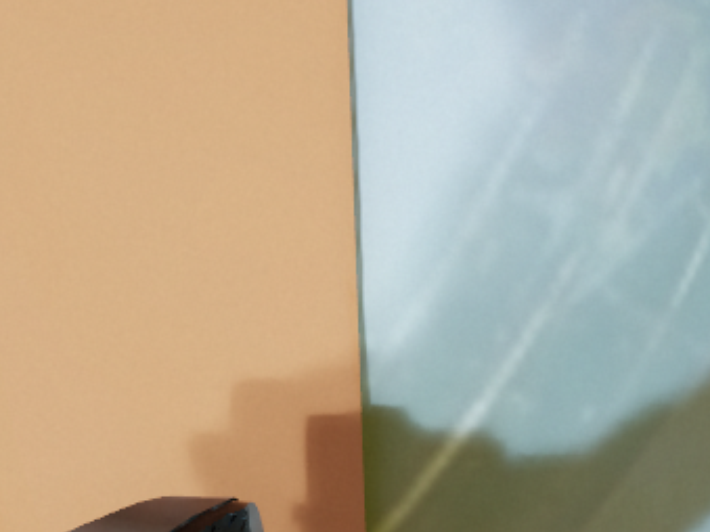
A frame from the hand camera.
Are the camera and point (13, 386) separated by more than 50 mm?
Yes.

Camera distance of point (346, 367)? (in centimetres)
8.9

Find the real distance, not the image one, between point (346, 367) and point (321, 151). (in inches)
1.5

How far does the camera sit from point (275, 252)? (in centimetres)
8.6

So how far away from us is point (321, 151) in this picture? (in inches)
3.3

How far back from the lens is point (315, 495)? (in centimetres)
9.1

